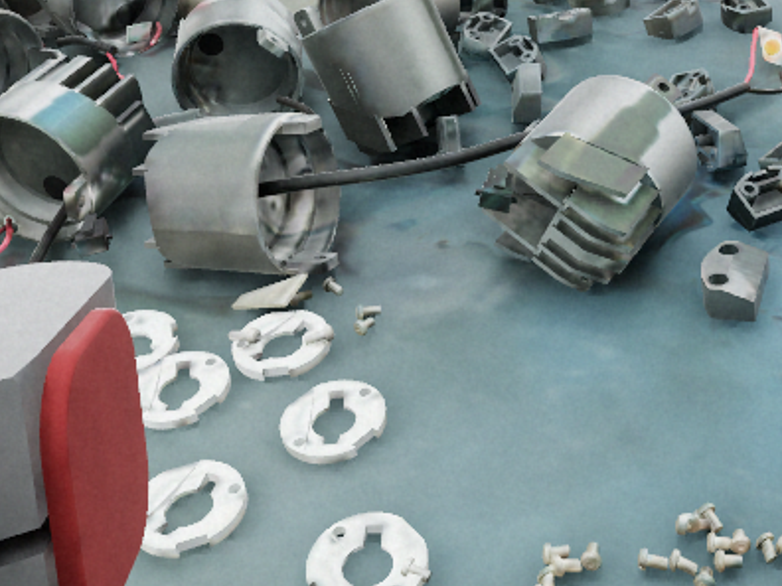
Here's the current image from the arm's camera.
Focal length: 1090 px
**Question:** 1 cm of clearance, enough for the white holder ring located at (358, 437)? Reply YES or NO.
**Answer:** NO

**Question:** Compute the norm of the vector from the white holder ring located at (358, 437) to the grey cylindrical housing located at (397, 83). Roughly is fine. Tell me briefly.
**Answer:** ~12 cm

